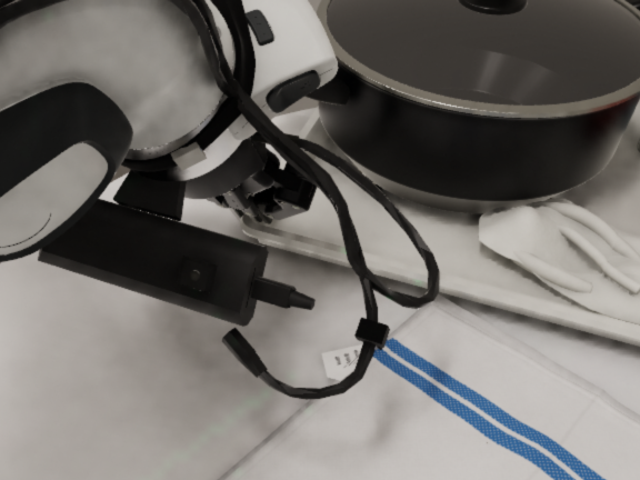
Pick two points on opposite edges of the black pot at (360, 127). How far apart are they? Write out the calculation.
Real size ~ 21.8 cm
Edges: (325, 130), (612, 158)
Size in pixels = sqrt((612 - 325)**2 + (158 - 130)**2) = 288 px
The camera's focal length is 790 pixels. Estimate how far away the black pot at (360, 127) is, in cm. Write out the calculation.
Depth = focal length * real size / size in pixels = 790 * 21.8 / 288 = 59.8 cm
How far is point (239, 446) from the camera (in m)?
0.475
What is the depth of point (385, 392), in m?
0.499
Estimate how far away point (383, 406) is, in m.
0.491
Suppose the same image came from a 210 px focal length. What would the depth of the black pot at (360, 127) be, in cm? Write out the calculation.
Depth = focal length * real size / size in pixels = 210 * 21.8 / 288 = 15.9 cm
